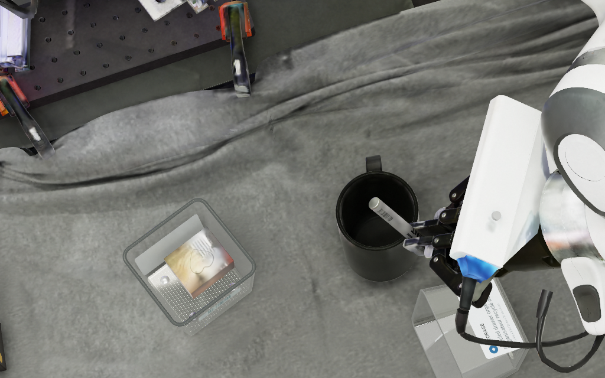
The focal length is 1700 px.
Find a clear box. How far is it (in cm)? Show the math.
Location: (240, 282)
Endpoints: (159, 223), (226, 310)
Span in pixels = √((226 - 159)² + (310 - 223)²) = 110 px
Physical span ≈ 11.2 cm
Distance = focal length × physical span / span in pixels = 1700 × 11.2 / 110 = 173.1 cm
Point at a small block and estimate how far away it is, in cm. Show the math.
Location: (199, 261)
Endpoints: (178, 279), (222, 246)
Span in pixels = √((222 - 178)² + (279 - 246)²) = 55 px
Physical span ≈ 5.6 cm
Distance = focal length × physical span / span in pixels = 1700 × 5.6 / 55 = 173.1 cm
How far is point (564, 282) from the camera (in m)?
1.715
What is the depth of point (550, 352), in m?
1.691
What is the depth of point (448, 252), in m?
1.410
